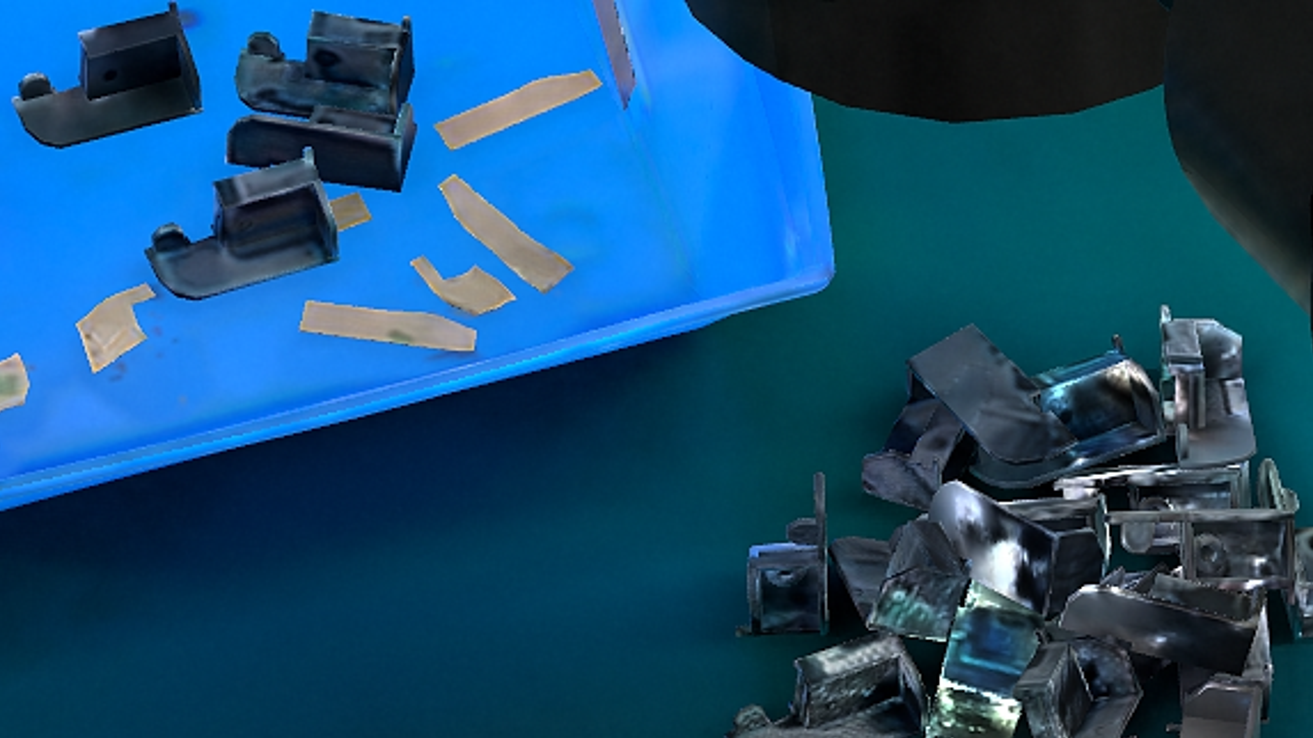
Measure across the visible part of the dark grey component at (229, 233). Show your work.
Real span ≈ 2.4 cm
Edges: (148, 260), (329, 201)
Span in pixels = √((329 - 148)² + (260 - 201)²) = 190 px
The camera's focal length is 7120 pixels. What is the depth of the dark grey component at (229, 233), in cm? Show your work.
Distance from the camera = focal length · real span / span in pixels = 7120 · 2.4 / 190 = 89.9 cm
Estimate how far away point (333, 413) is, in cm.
82.5
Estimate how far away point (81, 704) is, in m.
0.851
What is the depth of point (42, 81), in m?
0.898
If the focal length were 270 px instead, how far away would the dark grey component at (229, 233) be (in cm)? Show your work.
Distance from the camera = focal length · real span / span in pixels = 270 · 2.4 / 190 = 3.4 cm
